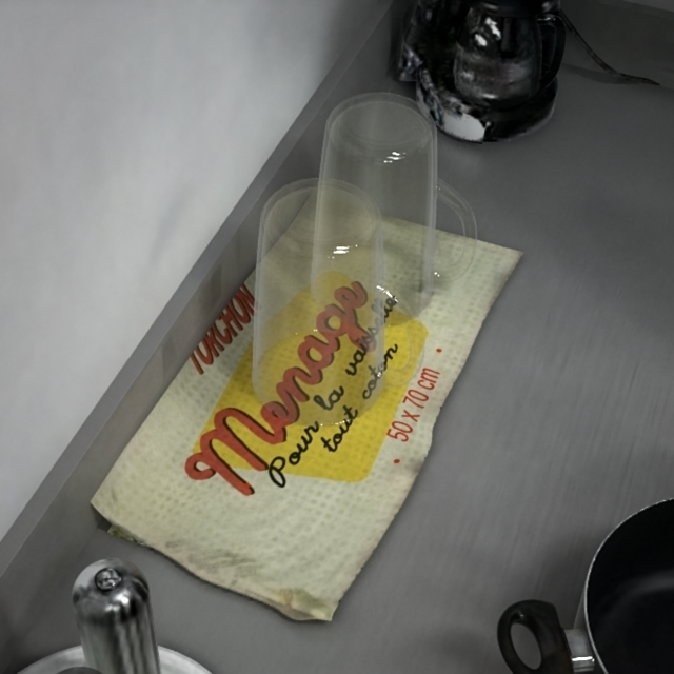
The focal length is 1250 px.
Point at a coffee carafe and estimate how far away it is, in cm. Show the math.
Position in the image: (501, 68)
Edge pixels: (454, 58), (561, 65)
Size in pixels = sqrt((561 - 454)**2 + (65 - 58)**2) = 107 px
True size ~ 12.9 cm
Depth = focal length * true size / size in pixels = 1250 * 12.9 / 107 = 150.7 cm
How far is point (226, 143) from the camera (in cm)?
119.9
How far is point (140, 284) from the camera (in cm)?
109.4
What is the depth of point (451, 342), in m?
1.29
